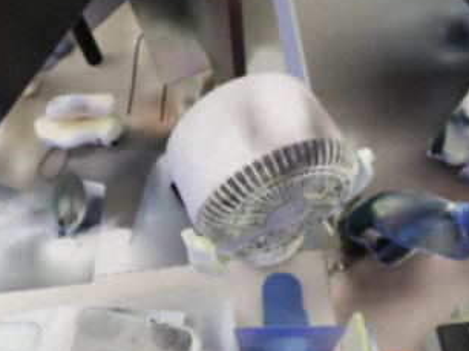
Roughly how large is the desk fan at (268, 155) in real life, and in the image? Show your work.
True size ≈ 22.2 cm
Edge pixels: (180, 235), (322, 107)
Size in the image = √((322 − 180)² + (235 − 107)²) = 191 px
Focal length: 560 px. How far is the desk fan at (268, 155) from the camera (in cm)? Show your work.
Distance from the camera = focal length × true size ÷ size in the image = 560 × 22.2 ÷ 191 = 65.1 cm
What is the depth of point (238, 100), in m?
0.634
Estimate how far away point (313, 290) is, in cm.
83.3
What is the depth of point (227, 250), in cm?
67.4
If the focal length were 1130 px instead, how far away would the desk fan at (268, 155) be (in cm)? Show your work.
Distance from the camera = focal length × true size ÷ size in the image = 1130 × 22.2 ÷ 191 = 131.3 cm
